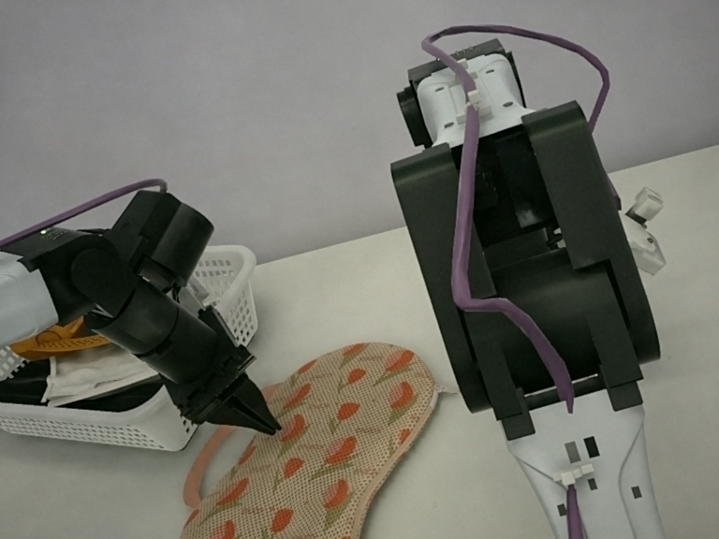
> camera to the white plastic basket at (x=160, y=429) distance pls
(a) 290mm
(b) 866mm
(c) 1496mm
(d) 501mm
b
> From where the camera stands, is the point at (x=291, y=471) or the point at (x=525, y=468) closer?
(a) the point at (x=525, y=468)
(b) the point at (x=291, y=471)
a
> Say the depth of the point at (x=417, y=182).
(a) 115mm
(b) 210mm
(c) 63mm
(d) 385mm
d
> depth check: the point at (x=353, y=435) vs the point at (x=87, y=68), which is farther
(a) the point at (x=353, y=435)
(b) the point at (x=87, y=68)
b
